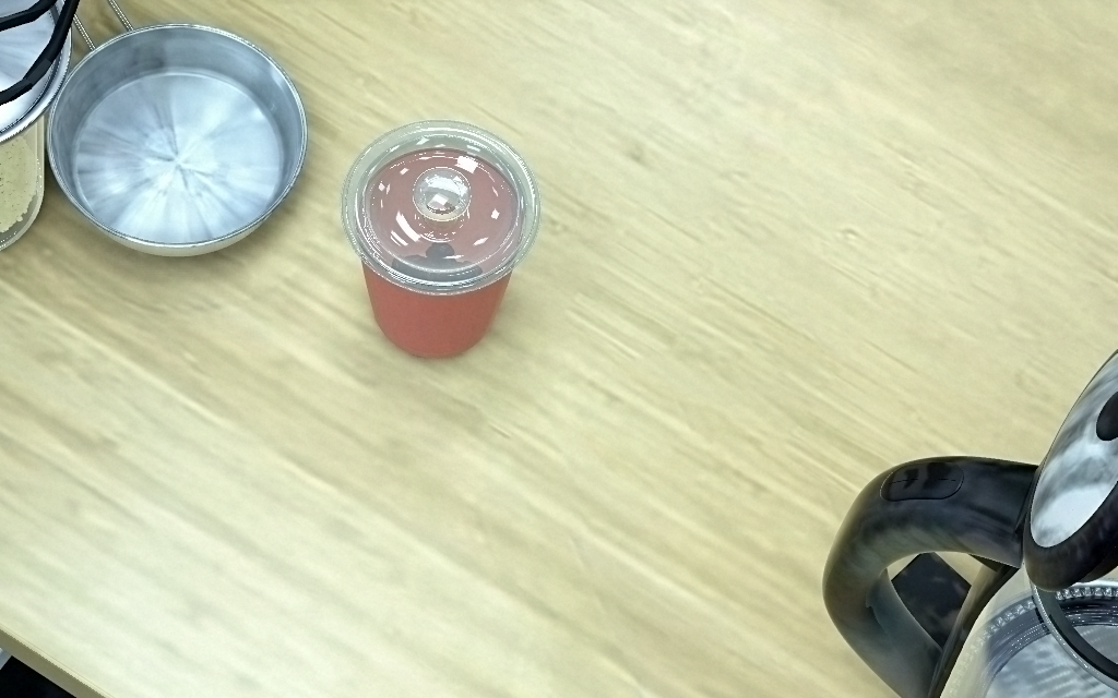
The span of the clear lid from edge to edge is 0.09 m.
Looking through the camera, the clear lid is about 1.99 m away.
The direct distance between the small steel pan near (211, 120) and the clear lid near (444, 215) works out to 0.19 m.
